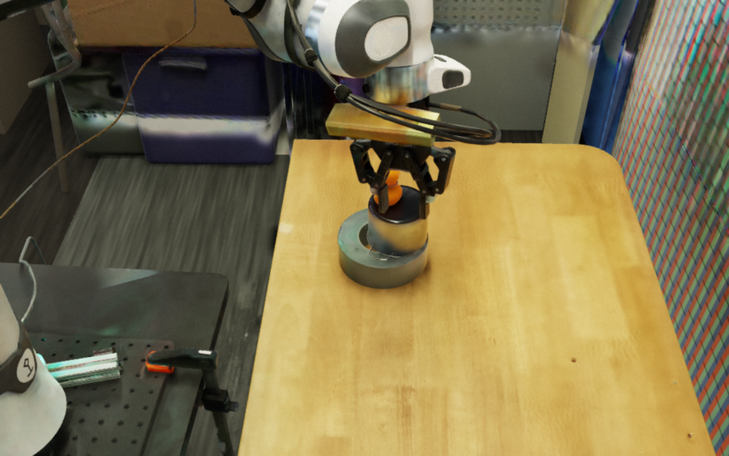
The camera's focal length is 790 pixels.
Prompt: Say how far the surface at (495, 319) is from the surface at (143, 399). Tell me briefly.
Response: 50.5 centimetres

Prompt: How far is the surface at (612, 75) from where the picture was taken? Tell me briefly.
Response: The camera is 240.9 centimetres from the surface at (612, 75).

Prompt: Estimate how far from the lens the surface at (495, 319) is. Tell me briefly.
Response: Maybe 115.7 centimetres.

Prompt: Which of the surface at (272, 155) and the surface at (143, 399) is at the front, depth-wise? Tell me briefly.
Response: I'd say the surface at (143, 399).

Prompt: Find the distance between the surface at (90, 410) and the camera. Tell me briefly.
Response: I'd estimate 101.8 centimetres.

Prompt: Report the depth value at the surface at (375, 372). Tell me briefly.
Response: About 108.6 centimetres.

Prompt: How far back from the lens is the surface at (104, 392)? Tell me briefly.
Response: Close to 104.0 centimetres.

